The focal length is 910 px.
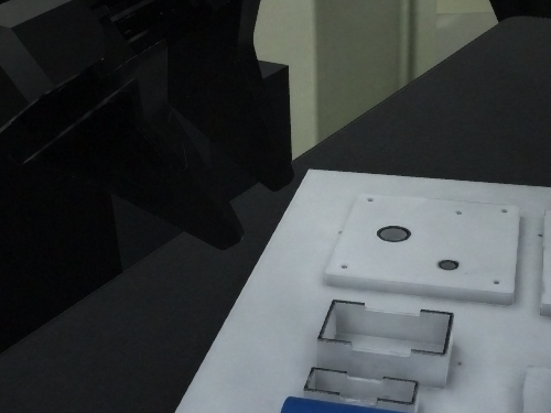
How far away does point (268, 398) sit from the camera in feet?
1.511

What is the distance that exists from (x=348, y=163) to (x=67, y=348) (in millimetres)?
293

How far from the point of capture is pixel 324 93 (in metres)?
2.075

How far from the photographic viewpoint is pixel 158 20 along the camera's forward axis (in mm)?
334

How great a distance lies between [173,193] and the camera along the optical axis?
30.6cm

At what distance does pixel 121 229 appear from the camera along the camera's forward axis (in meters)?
0.985

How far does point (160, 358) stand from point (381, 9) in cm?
174.3

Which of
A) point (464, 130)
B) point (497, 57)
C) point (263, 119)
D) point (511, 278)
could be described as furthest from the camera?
point (497, 57)

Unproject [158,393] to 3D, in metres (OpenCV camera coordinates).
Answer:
(-0.062, 0.099, 0.478)

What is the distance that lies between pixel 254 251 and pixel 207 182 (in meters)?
0.303

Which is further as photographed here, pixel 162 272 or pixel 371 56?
pixel 371 56

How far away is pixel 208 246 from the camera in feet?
2.016

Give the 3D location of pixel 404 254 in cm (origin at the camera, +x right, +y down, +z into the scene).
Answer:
(8.0, 3.0, 56.3)

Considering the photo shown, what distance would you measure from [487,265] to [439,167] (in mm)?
172

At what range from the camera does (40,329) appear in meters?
0.535

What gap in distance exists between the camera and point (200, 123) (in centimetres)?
36.2

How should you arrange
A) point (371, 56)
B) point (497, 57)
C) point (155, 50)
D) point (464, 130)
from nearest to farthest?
point (155, 50) < point (464, 130) < point (497, 57) < point (371, 56)

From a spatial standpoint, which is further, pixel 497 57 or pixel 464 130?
pixel 497 57

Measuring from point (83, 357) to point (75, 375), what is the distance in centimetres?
1.6

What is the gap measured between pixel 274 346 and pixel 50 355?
0.420 feet

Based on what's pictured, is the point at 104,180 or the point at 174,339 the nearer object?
the point at 104,180

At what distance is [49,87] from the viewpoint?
0.778ft

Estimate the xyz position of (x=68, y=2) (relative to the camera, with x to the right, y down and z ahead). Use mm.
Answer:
(-58, -57, 257)
